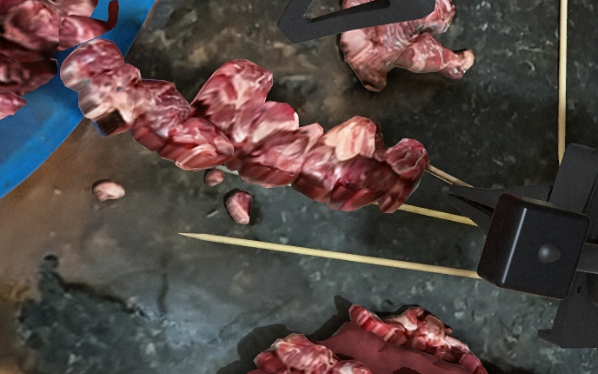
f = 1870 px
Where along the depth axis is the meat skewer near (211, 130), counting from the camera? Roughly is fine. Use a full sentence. Looking through the camera, the meat skewer near (211, 130) is about 100 cm away.
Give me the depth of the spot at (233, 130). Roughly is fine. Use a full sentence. Along the camera's viewing axis, the spot at (233, 130) is 101 cm out.
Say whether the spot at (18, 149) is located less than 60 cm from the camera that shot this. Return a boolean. False
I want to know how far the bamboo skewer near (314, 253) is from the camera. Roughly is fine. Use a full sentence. The range from the camera to the bamboo skewer near (314, 253) is 114 cm.
